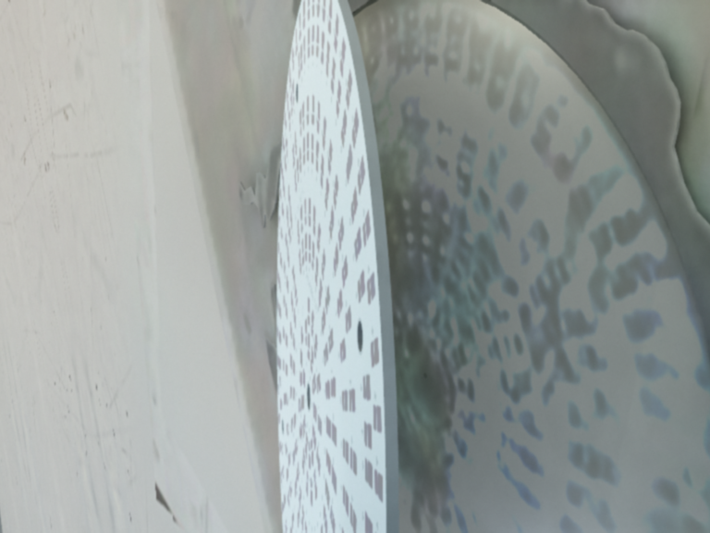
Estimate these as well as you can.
| measured depth of the surface at (116, 170) | 348 mm. |
| measured depth of the surface at (292, 369) | 178 mm. |
| measured depth of the surface at (162, 160) | 295 mm. |
| measured depth of the surface at (161, 91) | 285 mm. |
| measured depth of the surface at (72, 73) | 390 mm. |
| measured depth of the surface at (327, 155) | 126 mm. |
| the surface at (12, 371) distance to camera | 754 mm. |
